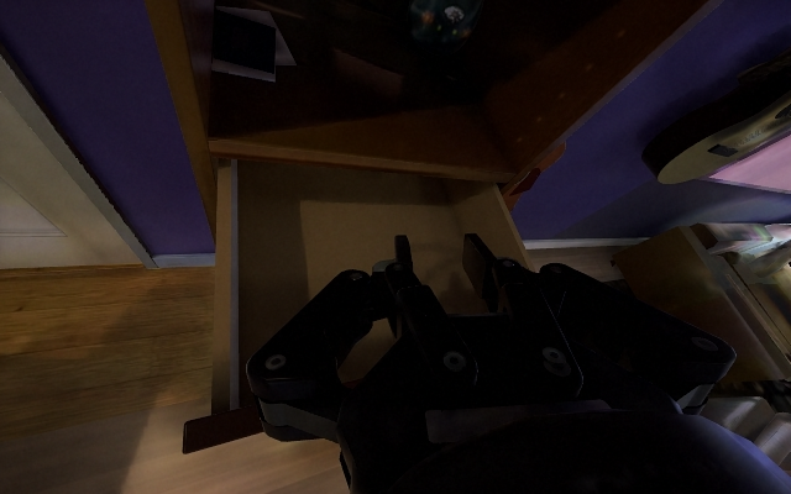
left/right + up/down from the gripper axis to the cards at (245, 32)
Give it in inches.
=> left by 6.5 in, up by 5.8 in
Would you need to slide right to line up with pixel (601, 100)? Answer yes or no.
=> yes
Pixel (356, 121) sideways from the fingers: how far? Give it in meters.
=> left by 0.056 m
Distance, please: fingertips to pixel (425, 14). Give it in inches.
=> about 14.9 in
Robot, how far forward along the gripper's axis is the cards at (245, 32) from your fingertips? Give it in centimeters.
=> about 20.8 cm
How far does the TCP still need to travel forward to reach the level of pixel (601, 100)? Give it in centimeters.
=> about 15.3 cm
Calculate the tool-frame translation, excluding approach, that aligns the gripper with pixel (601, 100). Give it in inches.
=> right by 7.3 in, up by 3.3 in
